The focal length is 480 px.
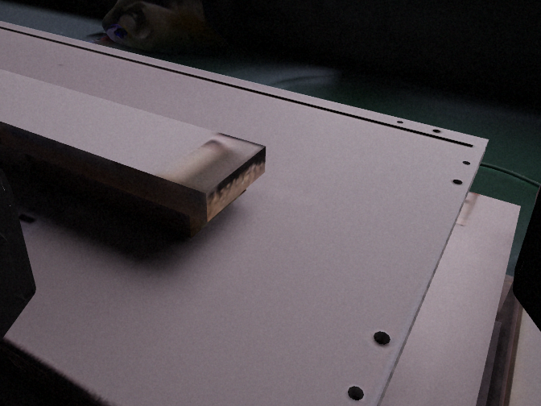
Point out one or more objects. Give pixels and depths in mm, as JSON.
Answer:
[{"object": "long white board", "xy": [140, 138], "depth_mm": 284}]

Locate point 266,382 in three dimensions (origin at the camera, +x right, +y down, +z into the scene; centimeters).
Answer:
(-0.2, 7.2, 19.0)

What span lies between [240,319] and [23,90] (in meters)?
0.24

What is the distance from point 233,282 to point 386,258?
0.276 ft

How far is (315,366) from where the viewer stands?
0.645ft

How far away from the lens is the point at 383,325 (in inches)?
8.52

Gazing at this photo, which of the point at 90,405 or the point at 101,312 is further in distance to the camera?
the point at 101,312

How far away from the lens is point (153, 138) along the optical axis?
0.935ft

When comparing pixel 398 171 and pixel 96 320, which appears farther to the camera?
pixel 398 171

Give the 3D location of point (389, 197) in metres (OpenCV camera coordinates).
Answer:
(0.077, -0.003, 0.307)

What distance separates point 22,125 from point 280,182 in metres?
0.16

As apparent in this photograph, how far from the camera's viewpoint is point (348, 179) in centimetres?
32.4

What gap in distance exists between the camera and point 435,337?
39.7 centimetres

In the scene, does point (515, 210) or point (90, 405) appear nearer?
point (90, 405)

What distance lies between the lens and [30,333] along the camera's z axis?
0.674ft

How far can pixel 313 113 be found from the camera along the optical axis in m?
0.41

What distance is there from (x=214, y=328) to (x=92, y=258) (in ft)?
0.27

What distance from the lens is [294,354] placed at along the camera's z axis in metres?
0.20
